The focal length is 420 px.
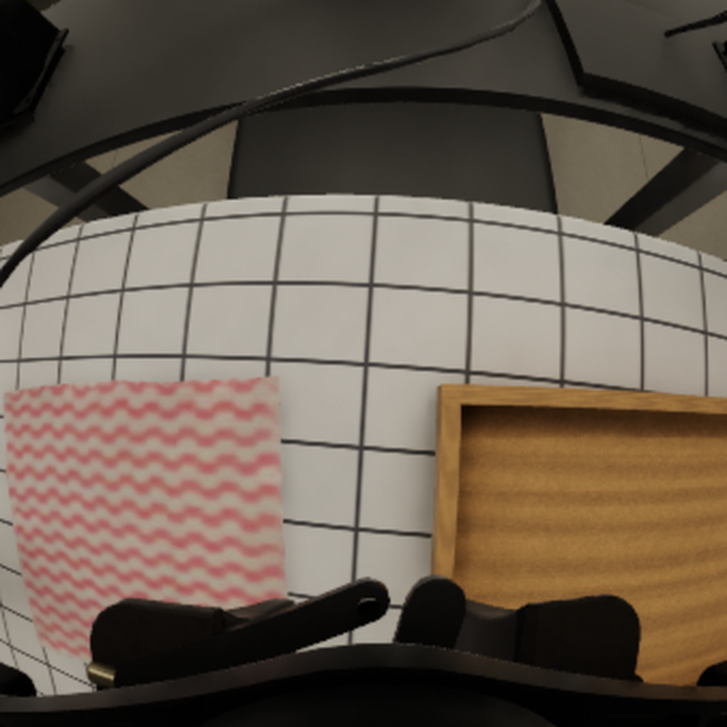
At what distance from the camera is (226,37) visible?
0.713 feet

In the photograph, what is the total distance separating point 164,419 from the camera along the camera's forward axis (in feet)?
0.669

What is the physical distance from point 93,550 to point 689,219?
1429mm

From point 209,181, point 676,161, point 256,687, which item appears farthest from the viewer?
point 209,181

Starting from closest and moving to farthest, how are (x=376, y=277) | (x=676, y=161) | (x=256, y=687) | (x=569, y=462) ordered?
1. (x=256, y=687)
2. (x=569, y=462)
3. (x=376, y=277)
4. (x=676, y=161)

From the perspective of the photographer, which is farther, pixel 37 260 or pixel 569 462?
pixel 37 260

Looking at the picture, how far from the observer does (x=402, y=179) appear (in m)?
0.735

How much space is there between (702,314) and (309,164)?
28.76 inches

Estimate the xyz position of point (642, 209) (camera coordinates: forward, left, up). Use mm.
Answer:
(373, -300, 182)

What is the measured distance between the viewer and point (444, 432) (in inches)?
6.63

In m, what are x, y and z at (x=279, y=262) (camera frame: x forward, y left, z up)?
(0.209, 0.042, 0.052)

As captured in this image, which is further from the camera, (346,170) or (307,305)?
(346,170)

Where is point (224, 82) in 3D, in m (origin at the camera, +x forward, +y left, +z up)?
(0.212, 0.083, 0.176)

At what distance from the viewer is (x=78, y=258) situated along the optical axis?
22.3 cm

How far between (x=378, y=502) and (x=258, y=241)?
146mm

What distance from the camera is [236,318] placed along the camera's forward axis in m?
0.208

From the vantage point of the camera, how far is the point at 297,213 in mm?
211

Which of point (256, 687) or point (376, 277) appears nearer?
point (256, 687)

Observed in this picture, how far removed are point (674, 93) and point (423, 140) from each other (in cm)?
62.7

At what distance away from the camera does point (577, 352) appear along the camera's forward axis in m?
0.191

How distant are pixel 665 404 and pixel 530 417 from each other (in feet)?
0.222

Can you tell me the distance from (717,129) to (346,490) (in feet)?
1.092

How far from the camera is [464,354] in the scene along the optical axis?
0.642 feet
